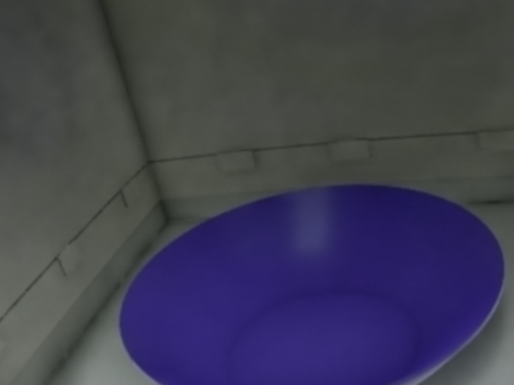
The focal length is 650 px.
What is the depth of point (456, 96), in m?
0.419
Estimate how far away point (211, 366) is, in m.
0.349
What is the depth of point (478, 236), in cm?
33.2
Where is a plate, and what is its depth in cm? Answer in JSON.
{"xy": [299, 335], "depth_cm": 36.8}
